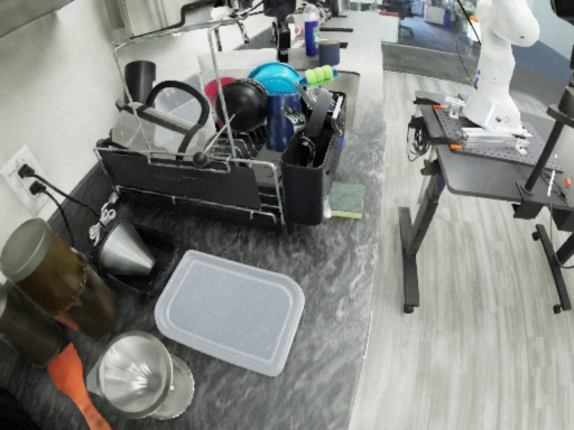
depth of the black dish rack at (224, 183) relative to the footed metal cone at (123, 375), how much more
In mm, please. 133 millimeters
depth of point (428, 304) relative to the orange scraper at (72, 381), how much more
In mm, please. 917 millimeters
depth of point (521, 418) relative to the brown translucent canister at (98, 311), how much more
In mm, please. 393 millimeters
Tell me how far into the scene the translucent plastic tray lid at (248, 308) sits, measured from the camera. In mm, please. 408 millimeters
